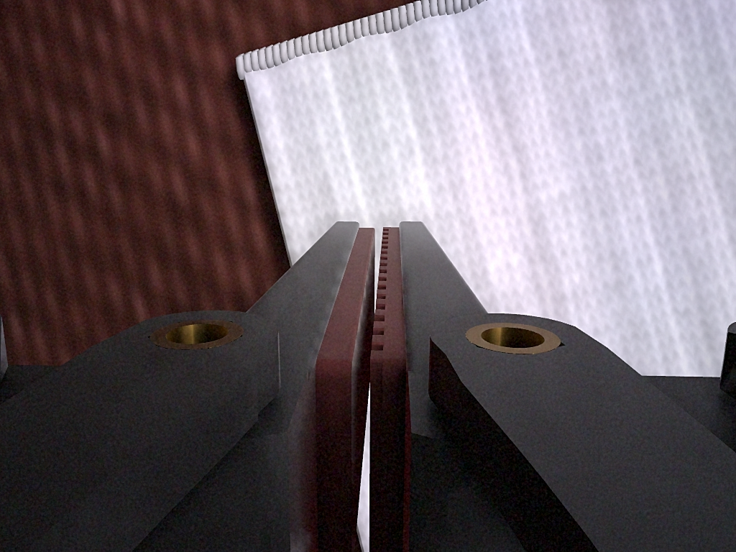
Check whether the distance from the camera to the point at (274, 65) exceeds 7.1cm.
yes
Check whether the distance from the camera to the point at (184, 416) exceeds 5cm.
no
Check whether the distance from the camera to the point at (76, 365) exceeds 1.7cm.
yes
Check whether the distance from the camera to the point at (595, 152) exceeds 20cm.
no
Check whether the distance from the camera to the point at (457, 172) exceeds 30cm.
no
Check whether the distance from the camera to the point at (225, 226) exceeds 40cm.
no
